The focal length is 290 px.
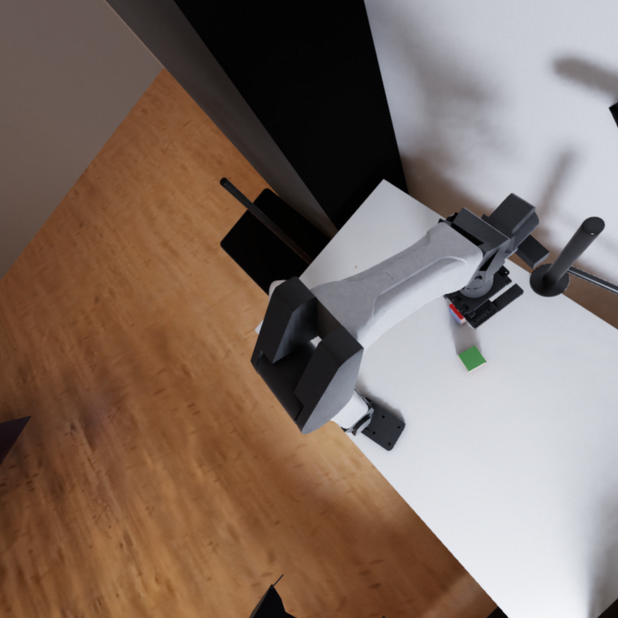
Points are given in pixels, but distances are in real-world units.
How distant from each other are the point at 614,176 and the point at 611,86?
13.1cm

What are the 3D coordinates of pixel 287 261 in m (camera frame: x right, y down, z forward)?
(-0.047, -0.154, 1.122)

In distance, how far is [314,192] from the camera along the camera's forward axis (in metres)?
0.748

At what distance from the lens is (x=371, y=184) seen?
847 millimetres

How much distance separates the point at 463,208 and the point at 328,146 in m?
0.457

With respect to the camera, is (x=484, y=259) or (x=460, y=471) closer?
(x=484, y=259)

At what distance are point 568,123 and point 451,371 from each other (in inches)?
17.49

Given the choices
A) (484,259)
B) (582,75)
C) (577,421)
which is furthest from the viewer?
(577,421)

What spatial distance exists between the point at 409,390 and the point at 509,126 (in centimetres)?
52.2

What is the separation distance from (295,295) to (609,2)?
0.449 meters

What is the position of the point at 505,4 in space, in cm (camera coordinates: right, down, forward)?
(25.9, -38.2, 36.9)

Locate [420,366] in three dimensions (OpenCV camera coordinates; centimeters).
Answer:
(25.4, 13.0, 57.7)

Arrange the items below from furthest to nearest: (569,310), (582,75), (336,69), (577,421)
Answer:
(336,69) → (569,310) → (577,421) → (582,75)

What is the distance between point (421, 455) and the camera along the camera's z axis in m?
0.524

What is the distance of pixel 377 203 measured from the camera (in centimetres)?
74.8

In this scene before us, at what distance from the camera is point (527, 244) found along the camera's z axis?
1.270ft

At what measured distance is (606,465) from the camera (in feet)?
1.215

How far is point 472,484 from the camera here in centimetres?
46.3

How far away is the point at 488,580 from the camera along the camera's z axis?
1.335ft

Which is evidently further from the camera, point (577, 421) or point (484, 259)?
point (577, 421)

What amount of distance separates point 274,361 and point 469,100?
585 mm

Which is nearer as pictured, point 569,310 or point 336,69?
point 569,310

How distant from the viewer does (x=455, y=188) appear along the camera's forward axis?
74.4cm
